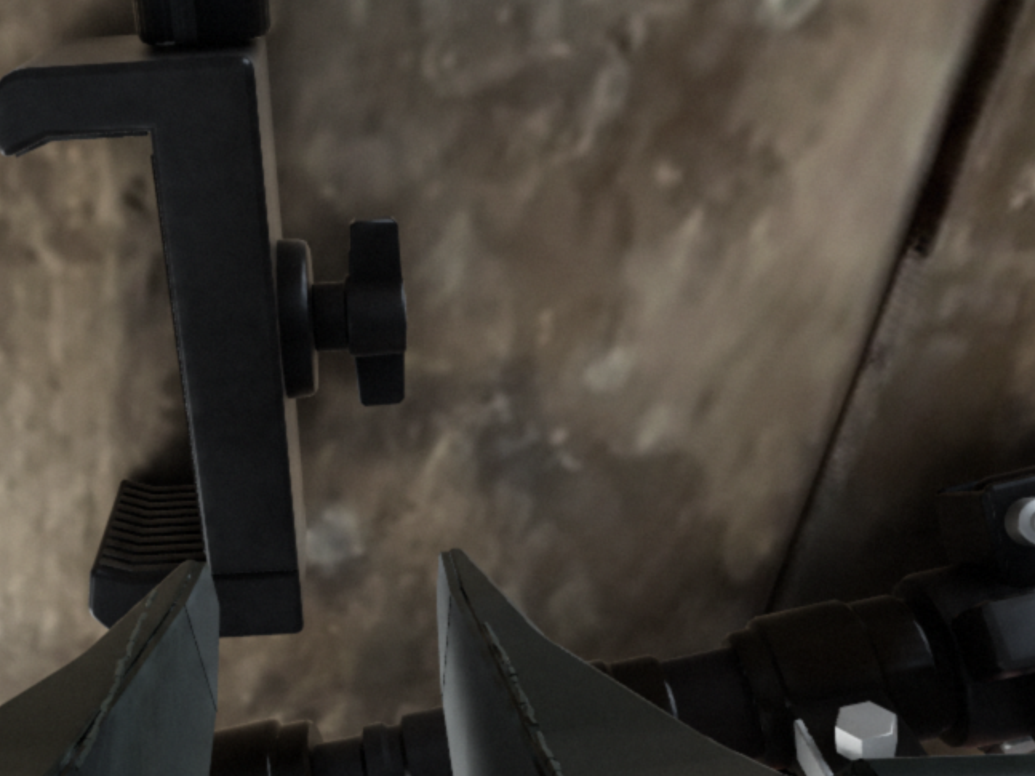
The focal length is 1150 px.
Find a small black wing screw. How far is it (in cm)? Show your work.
Position in the image: (368, 306)
Opposite edges: (354, 217), (363, 404)
Size in the image = √((363 − 354)² + (404 − 217)²) = 187 px
Physical size ≈ 2.8 cm
Depth = focal length × physical size / size in the image = 1150 × 2.8 / 187 = 17.2 cm
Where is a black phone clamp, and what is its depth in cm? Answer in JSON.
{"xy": [71, 93], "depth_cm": 13.8}
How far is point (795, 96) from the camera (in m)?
0.171
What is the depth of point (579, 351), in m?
0.188
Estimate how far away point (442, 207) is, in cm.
17.5
